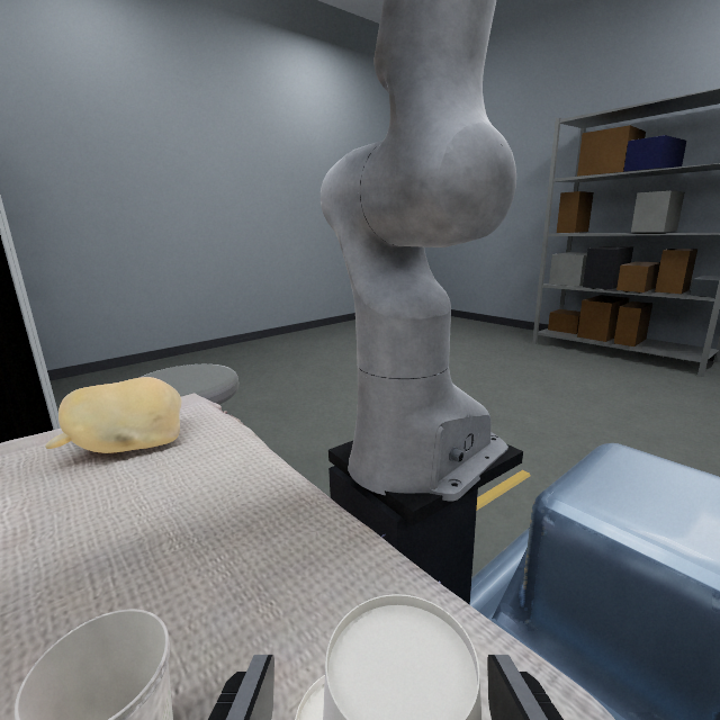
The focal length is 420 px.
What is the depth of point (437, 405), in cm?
47.8
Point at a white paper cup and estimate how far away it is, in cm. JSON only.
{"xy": [161, 696], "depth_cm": 22.8}
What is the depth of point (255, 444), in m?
0.634
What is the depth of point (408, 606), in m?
0.170
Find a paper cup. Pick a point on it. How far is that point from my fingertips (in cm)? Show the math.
Where the fingertips would meet: pixel (380, 676), depth ≈ 15.3 cm
Paper cup: pixel (114, 646), depth ≈ 25.9 cm
Ahead = object depth - fingertip depth = 25.9 - 15.3 = 10.6 cm
Right of the fingertips ≈ -15.9 cm
Down from the fingertips ≈ 6.1 cm
Straight-line distance = √(ahead² + right² + down²) = √(10.6² + (-15.9)² + 6.1²) = 20.1 cm
